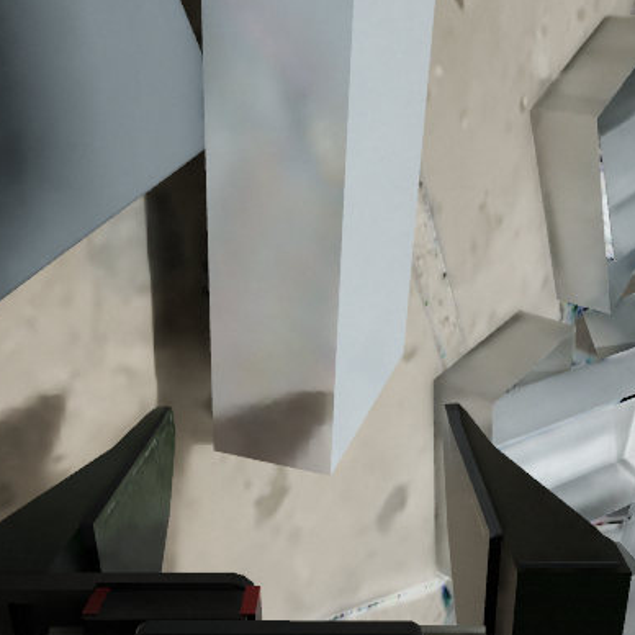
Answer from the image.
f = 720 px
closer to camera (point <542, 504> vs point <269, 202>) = Point <542, 504>.
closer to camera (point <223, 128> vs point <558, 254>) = Point <223, 128>.
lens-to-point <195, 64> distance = 237 millimeters.
